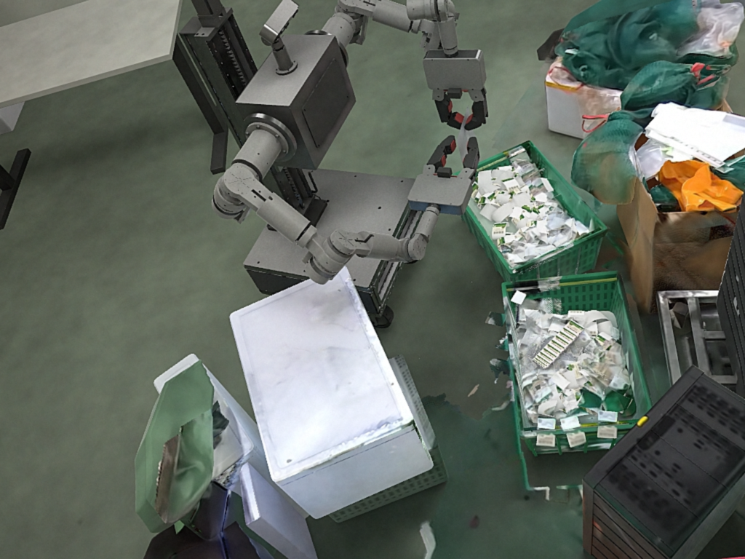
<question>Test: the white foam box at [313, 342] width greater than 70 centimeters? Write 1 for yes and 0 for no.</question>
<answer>0</answer>
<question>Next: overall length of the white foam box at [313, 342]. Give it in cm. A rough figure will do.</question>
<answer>close to 65 centimeters</answer>
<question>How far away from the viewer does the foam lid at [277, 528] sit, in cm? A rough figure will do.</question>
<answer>179 centimeters.</answer>
